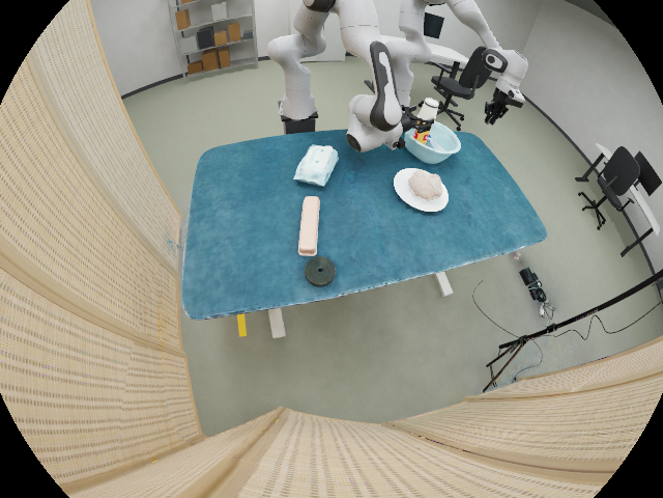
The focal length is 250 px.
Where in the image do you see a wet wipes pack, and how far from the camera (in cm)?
(317,168), 76.4 cm

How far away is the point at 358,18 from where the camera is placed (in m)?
0.448

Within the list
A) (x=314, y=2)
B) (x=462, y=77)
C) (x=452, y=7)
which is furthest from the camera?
(x=462, y=77)

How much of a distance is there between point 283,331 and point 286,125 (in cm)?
102.3

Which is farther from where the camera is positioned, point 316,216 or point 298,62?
point 298,62

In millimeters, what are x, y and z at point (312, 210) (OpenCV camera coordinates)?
(-57, -115, 729)

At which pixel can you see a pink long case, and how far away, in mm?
(310,223), 703 mm

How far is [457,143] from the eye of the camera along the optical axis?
2.896 ft

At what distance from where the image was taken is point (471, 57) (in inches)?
64.19

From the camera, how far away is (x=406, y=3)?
638 mm

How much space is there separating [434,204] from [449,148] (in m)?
0.358

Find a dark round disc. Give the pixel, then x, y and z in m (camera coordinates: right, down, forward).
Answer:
(318, 277), at (-0.033, 0.072, 0.630)

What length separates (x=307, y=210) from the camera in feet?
2.390

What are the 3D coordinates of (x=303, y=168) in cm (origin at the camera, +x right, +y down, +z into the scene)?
(-9.1, -25.7, 76.7)

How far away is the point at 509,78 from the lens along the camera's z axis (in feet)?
1.962

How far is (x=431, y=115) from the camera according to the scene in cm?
77.4

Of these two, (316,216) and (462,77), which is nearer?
(316,216)

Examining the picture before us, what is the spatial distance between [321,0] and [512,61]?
68.6 centimetres

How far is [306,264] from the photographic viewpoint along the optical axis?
648 millimetres

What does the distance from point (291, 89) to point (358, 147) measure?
1.578 ft
